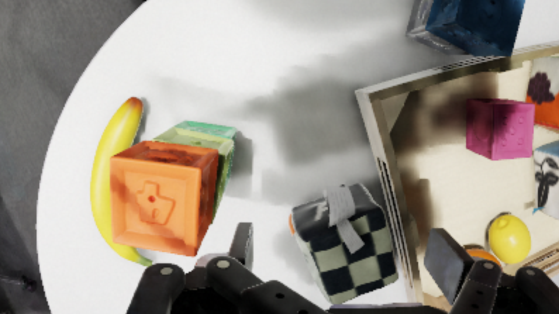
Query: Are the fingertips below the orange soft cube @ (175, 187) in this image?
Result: Yes.
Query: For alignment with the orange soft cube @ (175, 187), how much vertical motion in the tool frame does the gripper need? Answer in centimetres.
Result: Up 2cm.
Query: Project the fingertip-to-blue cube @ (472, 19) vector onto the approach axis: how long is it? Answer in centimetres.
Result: Roughly 7cm.
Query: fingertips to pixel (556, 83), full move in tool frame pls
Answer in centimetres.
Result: Right 24cm / up 10cm / forward 12cm.
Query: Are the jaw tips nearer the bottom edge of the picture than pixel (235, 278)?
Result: No.
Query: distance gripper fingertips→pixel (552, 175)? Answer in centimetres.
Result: Roughly 30cm.
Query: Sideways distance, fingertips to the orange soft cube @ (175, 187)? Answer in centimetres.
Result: Left 9cm.
